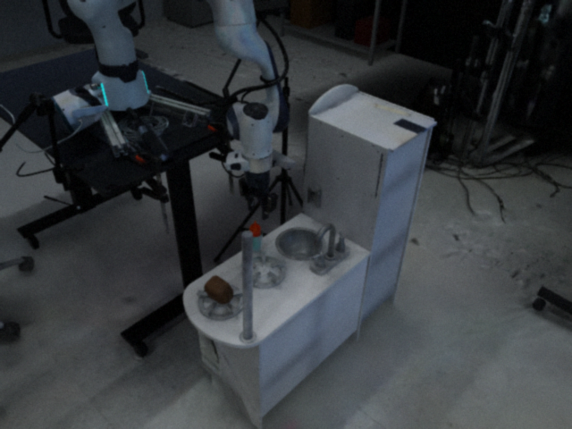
the grey burner grate located at x=262, y=270 / the brown toy located at x=215, y=292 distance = 0.21 meters
the office chair located at x=22, y=261 / the white curved panel located at x=337, y=92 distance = 1.47 meters
the point at x=370, y=205 / the point at x=124, y=332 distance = 0.98 meters
the point at x=257, y=317 / the point at x=153, y=86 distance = 0.99 meters
